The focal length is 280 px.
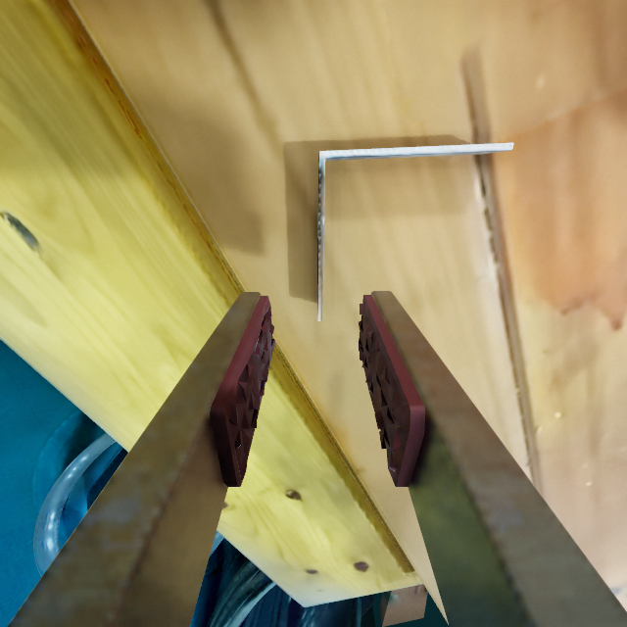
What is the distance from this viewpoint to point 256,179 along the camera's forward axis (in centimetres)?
11.3

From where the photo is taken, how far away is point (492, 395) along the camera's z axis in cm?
16.3

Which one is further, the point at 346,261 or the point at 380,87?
the point at 346,261

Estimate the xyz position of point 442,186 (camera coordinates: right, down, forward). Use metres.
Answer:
(0.052, -0.052, 0.113)

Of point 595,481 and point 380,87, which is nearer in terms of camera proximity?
point 380,87

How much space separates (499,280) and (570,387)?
3.47 inches

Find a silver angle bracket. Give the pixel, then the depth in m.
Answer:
[362,154], 0.091 m

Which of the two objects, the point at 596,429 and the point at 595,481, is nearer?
the point at 596,429

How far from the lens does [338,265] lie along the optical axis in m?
0.128

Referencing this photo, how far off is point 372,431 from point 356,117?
167mm

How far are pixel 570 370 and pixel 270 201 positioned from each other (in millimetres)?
183

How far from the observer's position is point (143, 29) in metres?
0.093

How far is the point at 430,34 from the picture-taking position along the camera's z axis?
9.3cm

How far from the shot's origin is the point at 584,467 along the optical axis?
0.628 feet

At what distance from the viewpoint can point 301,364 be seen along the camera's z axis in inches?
6.06

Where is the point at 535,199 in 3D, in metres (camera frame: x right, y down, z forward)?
(0.092, -0.047, 0.115)

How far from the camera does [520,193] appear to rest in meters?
0.114

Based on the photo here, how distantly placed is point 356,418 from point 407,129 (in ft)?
0.493
